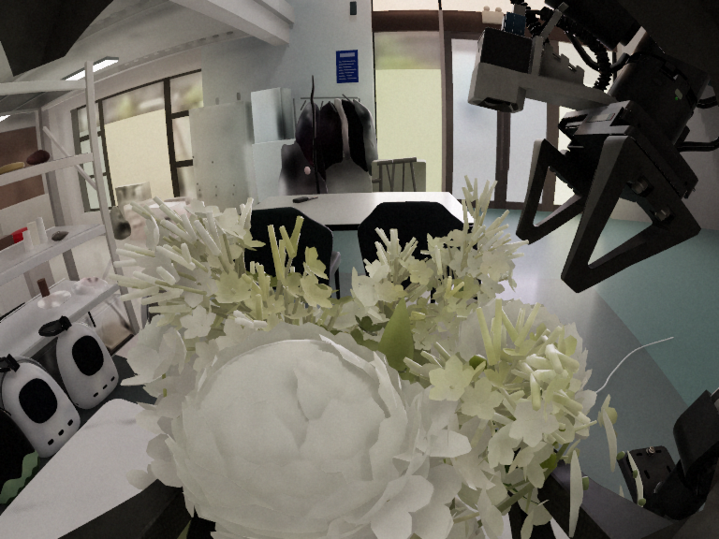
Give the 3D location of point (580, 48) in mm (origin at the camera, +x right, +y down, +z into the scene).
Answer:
(162, -162, 195)

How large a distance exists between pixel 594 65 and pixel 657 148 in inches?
4.21

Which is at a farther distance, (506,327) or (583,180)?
(583,180)

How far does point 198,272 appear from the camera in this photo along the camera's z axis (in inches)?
3.08

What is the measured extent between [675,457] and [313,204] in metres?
2.19

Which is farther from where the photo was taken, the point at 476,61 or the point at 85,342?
the point at 85,342

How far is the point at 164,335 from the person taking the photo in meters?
0.07

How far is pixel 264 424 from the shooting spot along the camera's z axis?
4.4 cm

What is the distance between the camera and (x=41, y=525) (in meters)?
0.24

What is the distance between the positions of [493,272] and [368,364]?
0.220 feet

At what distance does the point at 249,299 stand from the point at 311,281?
17 mm

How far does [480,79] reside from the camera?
0.17 meters

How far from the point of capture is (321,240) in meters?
1.52

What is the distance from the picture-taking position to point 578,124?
0.662 feet

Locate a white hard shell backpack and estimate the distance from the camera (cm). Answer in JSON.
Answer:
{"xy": [89, 357], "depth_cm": 136.2}

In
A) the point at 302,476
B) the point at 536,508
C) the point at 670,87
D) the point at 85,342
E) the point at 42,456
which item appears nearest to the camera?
the point at 302,476

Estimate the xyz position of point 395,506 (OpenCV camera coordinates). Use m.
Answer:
(0.005, 0.035, 0.046)

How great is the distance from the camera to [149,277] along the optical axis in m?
0.07
